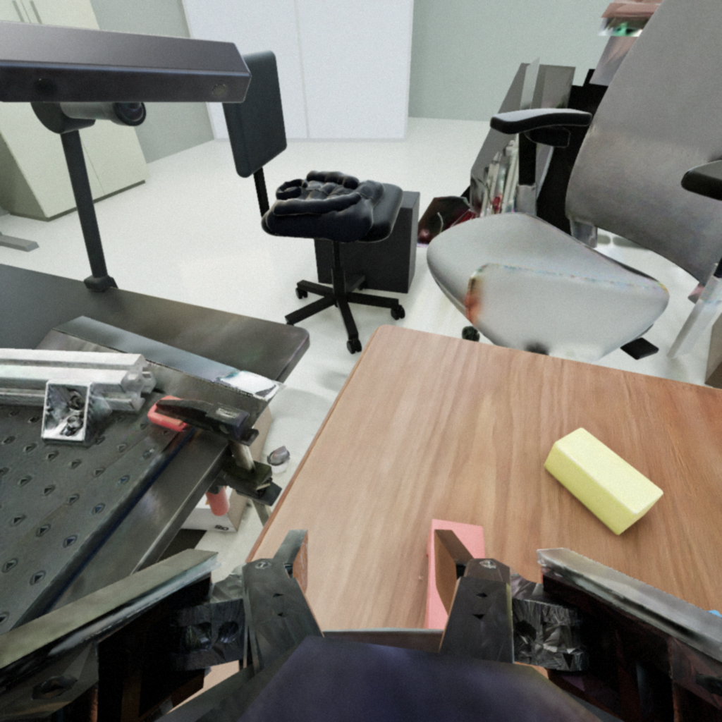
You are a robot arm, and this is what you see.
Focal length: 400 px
which nearer the long yellow block @ (x=618, y=482) or the grey chair @ (x=672, y=161) - the long yellow block
the jacket @ (x=302, y=204) camera depth - 123.4 centimetres
the point at (x=674, y=98) camera distance - 85.3 centimetres
larger camera distance the point at (x=517, y=383) or the point at (x=614, y=224) - the point at (x=614, y=224)
measured depth of the point at (x=644, y=114) - 89.8 centimetres
the point at (x=720, y=701) depth estimate - 5.8 centimetres
which nearer the point at (x=481, y=242) or the point at (x=574, y=614) - the point at (x=574, y=614)
the jacket @ (x=302, y=204)–the grey chair @ (x=672, y=161) distance - 94.4 centimetres
